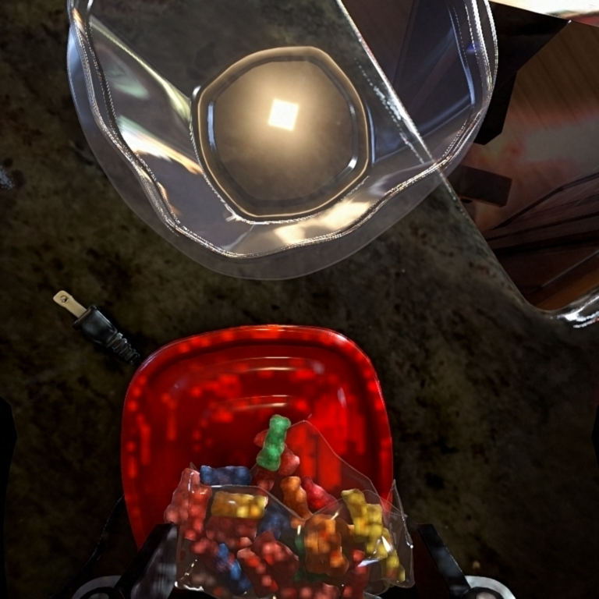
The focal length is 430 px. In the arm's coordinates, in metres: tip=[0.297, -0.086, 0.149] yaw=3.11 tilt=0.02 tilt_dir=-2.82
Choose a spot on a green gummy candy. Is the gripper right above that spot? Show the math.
Green gummy candy: pixel (267, 462)
Going straight down, the gripper lands at: (294, 450)
Offset right in the image ≈ -0.014 m
Offset up in the image ≈ 0.000 m
Image right, in the arm's axes = (cos(yaw), sin(yaw)) = (cos(3.11), sin(3.11)) = (-1.000, 0.032)
Image up, in the arm's axes = (-sin(yaw), cos(yaw)) = (-0.032, -1.000)
Move = offset right × image right + offset up × image up = -0.014 × (-1.000, 0.032) + 0.000 × (-0.032, -1.000) = (0.014, 0.000) m
New position = tip + move = (0.297, -0.086) + (0.014, 0.000) = (0.311, -0.086) m
Length of the move = √(0.014² + 0.000²) = 0.014 m
Lined up (within 0.02 m)? 0.014 < 0.02, so yes
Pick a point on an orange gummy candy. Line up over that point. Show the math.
Orange gummy candy: pixel (292, 492)
Going straight down, the gripper lands at: (294, 450)
Offset right in the image ≈ 0.000 m
Offset up in the image ≈ -0.019 m
Image right, in the arm's axes = (cos(yaw), sin(yaw)) = (cos(3.11), sin(3.11)) = (-1.000, 0.032)
Image up, in the arm's axes = (-sin(yaw), cos(yaw)) = (-0.032, -1.000)
Move = offset right × image right + offset up × image up = 0.000 × (-1.000, 0.032) + (-0.019) × (-0.032, -1.000) = (0.001, 0.019) m
New position = tip + move = (0.297, -0.086) + (0.001, 0.019) = (0.298, -0.067) m
Length of the move = √(0.001² + 0.019²) = 0.019 m
Lined up to begin with (within 0.02 m)? 0.019 < 0.02, so yes
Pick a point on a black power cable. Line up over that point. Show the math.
Black power cable: pixel (101, 335)
Going straight down, the gripper lands at: (294, 450)
Offset right in the image ≈ -0.109 m
Offset up in the image ≈ 0.068 m
Image right, in the arm's axes = (cos(yaw), sin(yaw)) = (cos(3.11), sin(3.11)) = (-1.000, 0.032)
Image up, in the arm's axes = (-sin(yaw), cos(yaw)) = (-0.032, -1.000)
Move = offset right × image right + offset up × image up = -0.109 × (-1.000, 0.032) + 0.068 × (-0.032, -1.000) = (0.107, -0.071) m
New position = tip + move = (0.297, -0.086) + (0.107, -0.071) = (0.404, -0.157) m
Length of the move = √(0.107² + (-0.071)²) = 0.128 m
Lined up to begin with (within 0.02 m)? 0.128 ≥ 0.02, so no
